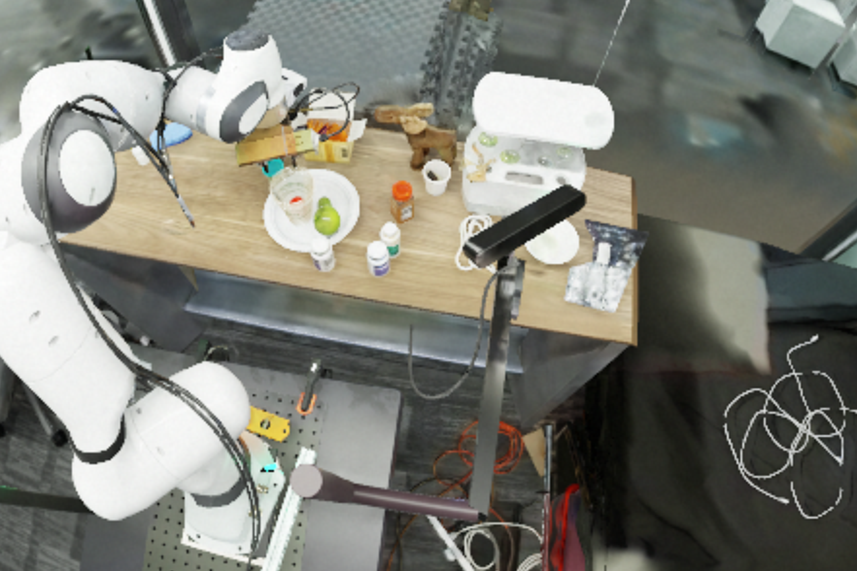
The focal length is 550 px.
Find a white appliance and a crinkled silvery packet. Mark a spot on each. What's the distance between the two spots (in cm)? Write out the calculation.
White appliance: pixel (556, 121), depth ≈ 97.3 cm
Crinkled silvery packet: pixel (605, 286), depth ≈ 118.1 cm
Difference in the image plane ≈ 33.6 cm
Depth difference = 118.1 - 97.3 = 20.8 cm
Straight-line distance = √(difference in the image plane² + depth difference²) = √(33.6² + 20.8²) = 39.5 cm
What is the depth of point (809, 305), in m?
1.479
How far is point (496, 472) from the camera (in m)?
2.015
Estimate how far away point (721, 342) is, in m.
1.395
